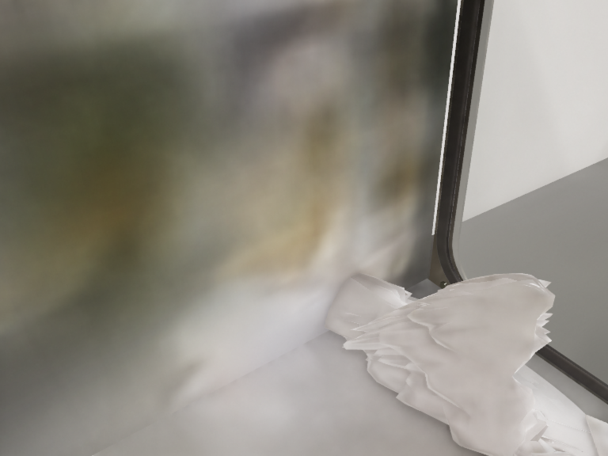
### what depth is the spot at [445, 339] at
Approx. 43.0 centimeters.

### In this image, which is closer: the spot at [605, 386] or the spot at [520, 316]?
The spot at [520, 316].

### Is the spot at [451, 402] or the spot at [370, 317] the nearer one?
The spot at [451, 402].

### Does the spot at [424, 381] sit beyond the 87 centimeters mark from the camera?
No.

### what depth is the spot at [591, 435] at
Approx. 48.7 centimeters.

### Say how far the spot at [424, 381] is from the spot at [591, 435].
Approx. 15.1 centimeters.

